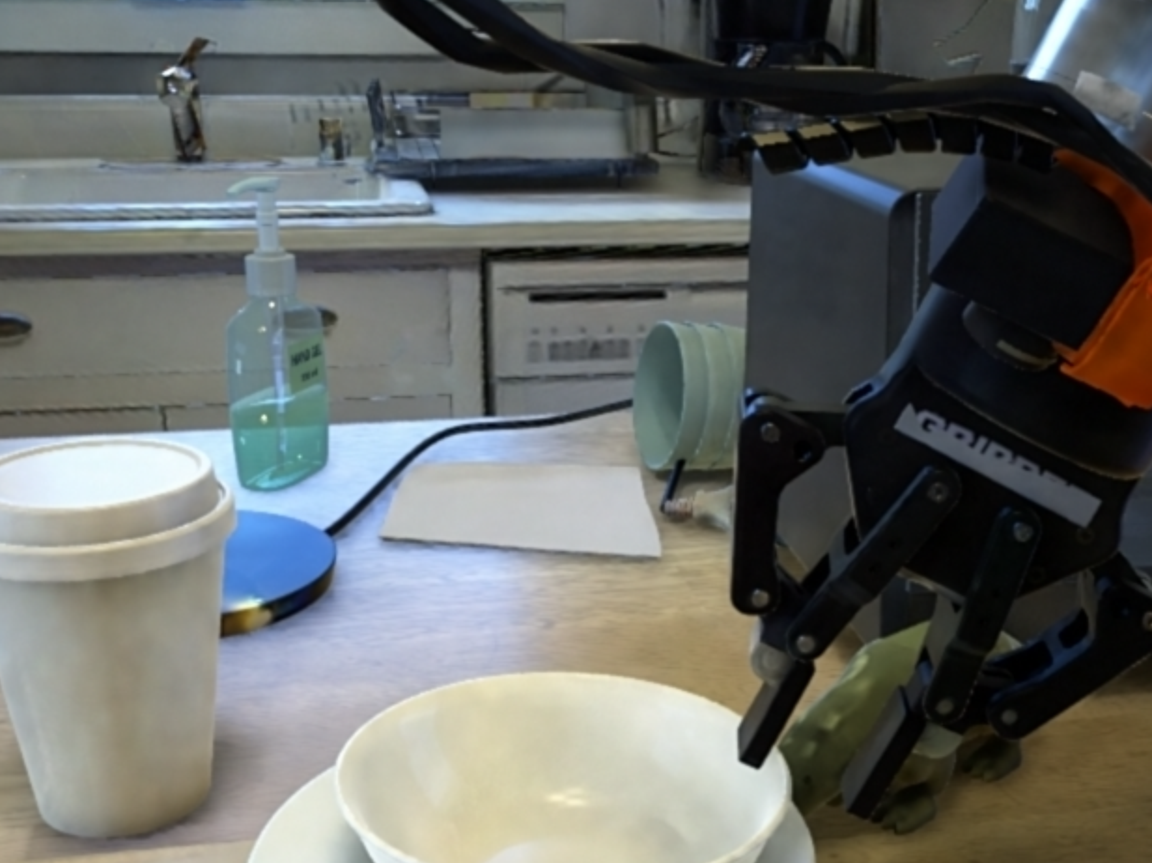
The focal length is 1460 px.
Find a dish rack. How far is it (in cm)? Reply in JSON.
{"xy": [473, 144], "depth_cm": 205.9}
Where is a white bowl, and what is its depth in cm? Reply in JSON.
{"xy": [469, 834], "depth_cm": 48.0}
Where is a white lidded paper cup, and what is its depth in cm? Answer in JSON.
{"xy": [150, 682], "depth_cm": 47.4}
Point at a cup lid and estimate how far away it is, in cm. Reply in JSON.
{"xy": [114, 533], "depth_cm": 45.0}
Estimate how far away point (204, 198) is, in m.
2.146
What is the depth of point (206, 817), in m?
0.508
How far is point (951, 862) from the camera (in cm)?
49.0
